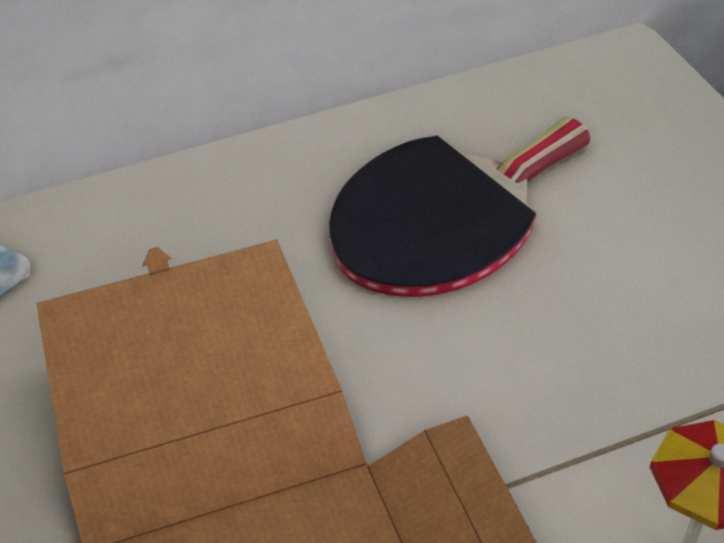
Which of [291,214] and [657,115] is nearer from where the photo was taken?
[291,214]

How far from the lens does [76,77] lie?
91.6 cm

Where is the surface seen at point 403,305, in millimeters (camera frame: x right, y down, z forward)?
(31, 26, 872)

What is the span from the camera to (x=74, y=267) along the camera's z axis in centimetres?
90.7

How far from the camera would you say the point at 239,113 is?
100.5 centimetres

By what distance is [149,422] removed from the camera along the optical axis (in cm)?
75.6

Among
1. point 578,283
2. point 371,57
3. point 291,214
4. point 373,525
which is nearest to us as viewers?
point 373,525

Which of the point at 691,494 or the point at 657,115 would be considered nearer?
the point at 691,494

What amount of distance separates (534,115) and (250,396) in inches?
16.11

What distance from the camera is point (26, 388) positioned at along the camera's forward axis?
0.822 metres

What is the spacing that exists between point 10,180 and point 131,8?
7.11 inches

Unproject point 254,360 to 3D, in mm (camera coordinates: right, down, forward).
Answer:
(-73, 60, 780)

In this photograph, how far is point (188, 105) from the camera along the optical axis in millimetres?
977

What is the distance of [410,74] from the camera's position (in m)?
1.054

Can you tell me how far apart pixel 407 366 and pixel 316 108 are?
305 millimetres

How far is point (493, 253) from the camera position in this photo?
0.889m

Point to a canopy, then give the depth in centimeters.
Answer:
(717, 494), 60.7 centimeters

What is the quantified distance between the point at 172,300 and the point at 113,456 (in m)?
0.112
